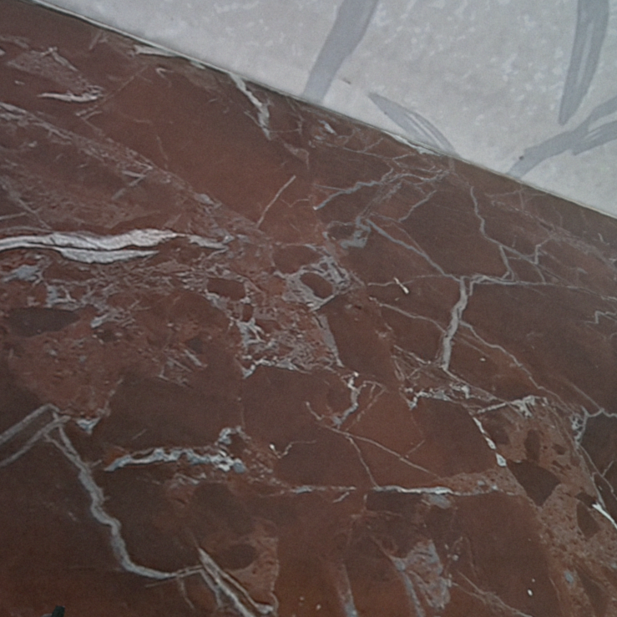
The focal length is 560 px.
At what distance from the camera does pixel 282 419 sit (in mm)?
254

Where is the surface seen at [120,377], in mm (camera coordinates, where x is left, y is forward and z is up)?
(79, 232, -29)

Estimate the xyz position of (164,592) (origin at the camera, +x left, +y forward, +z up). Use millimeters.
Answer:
(51, 194, -100)

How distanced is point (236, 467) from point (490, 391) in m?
0.161

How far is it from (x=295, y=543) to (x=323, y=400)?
2.70 inches

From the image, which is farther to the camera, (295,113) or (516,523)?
(295,113)

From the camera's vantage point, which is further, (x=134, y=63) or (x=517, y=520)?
(x=134, y=63)

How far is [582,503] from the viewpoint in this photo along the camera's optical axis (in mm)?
300

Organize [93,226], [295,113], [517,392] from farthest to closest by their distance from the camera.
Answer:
[295,113] → [517,392] → [93,226]

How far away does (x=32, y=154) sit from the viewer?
0.282 meters

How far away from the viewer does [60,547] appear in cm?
18.8

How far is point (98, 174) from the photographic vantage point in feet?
0.961

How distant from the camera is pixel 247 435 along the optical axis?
0.242 meters

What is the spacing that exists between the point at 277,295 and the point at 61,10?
247 millimetres

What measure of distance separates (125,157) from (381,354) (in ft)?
0.585

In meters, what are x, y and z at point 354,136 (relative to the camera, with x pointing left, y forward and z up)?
(-0.034, 0.417, 0.127)

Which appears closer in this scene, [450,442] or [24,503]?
[24,503]

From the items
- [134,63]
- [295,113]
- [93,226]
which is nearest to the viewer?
[93,226]

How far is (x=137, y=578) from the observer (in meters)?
0.193

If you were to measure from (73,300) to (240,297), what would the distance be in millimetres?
80

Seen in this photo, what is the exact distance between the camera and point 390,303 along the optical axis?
12.93 inches

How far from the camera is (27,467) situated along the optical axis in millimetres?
198

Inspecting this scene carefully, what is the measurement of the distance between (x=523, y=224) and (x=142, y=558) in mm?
369
